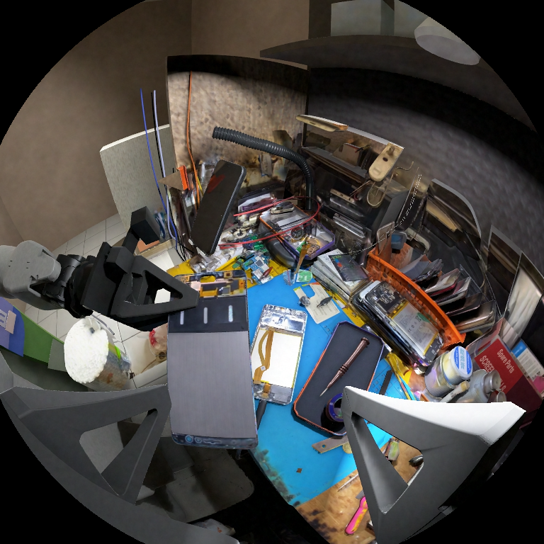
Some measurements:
Q: What left-right shift would put the TCP in line with the spot at pixel (x=282, y=429) (cm)? Roughly is fine.
A: right by 2
Q: What lateral and vertical jog brings the TCP onto the line toward the ribbed hose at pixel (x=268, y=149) (cm)? Roughly is fine.
A: right by 0; up by 26
Q: I need to line up with the phone screen at (x=220, y=367). How far sideways (cm)? Roughly is fine.
A: left by 3
Q: After going 8.2 centimetres forward, am I still short of the spot at pixel (x=253, y=442)? Answer yes or no.
A: no
Q: How far must the end effector travel sideways and vertically to aim directly at the spot at pixel (x=253, y=442) (cm)? Roughly is fine.
A: left by 1; down by 8
Q: The spot at pixel (x=199, y=230) is the target. How far do I shift sideways and vertically to align (cm)? Roughly is fine.
A: left by 13; up by 14
